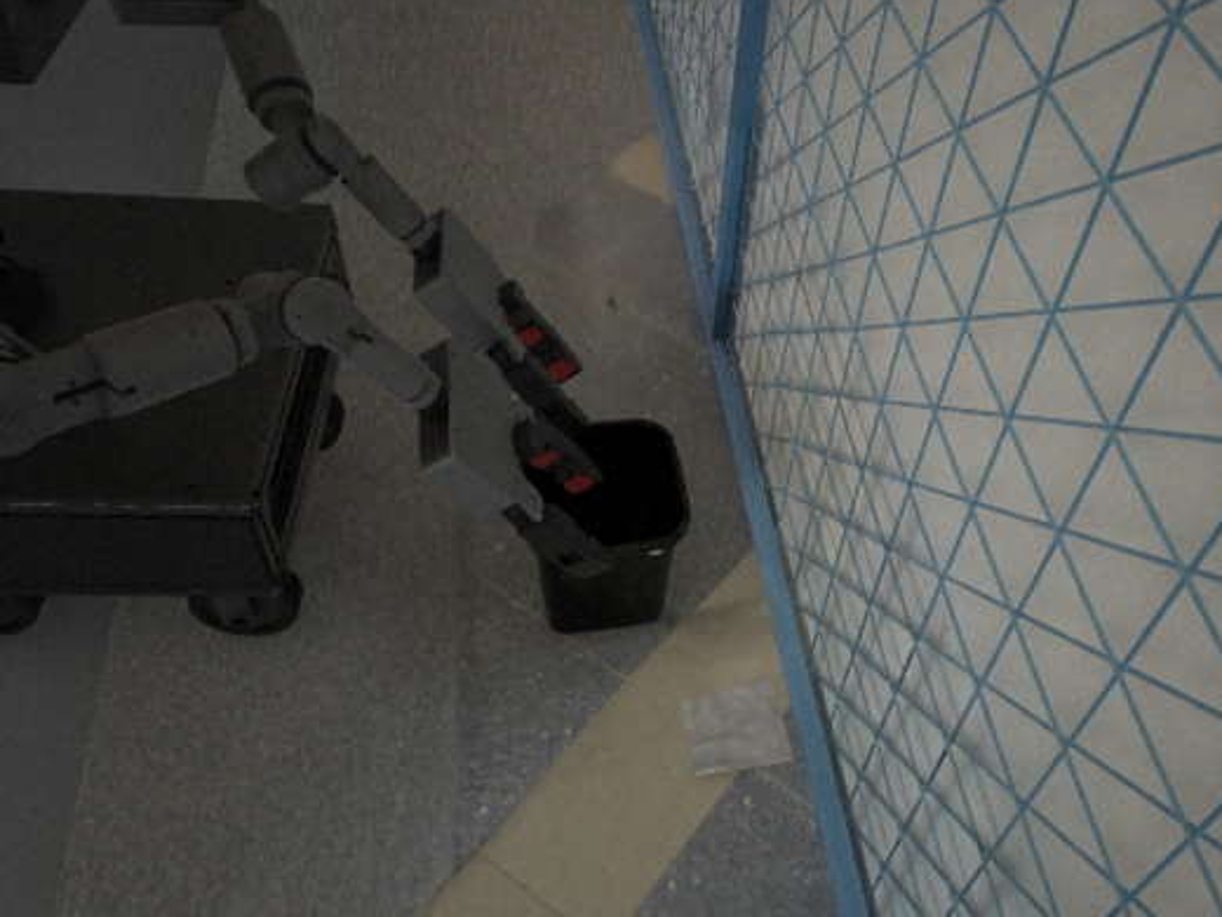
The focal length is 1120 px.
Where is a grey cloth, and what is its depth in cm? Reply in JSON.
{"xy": [732, 737], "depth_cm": 152.9}
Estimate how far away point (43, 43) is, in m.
0.94
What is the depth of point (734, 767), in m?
1.50
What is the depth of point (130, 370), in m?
0.94
